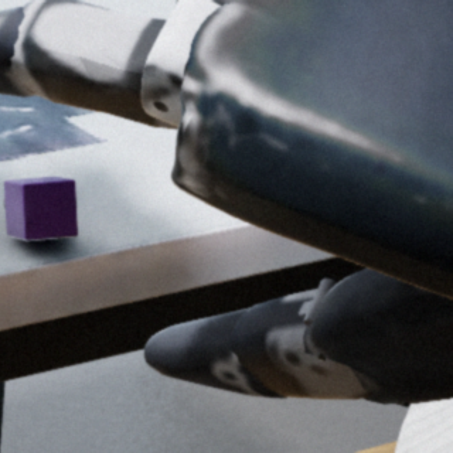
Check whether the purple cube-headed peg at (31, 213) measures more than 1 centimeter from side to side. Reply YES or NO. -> YES.
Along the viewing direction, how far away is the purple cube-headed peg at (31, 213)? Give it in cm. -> 82.0 centimeters.
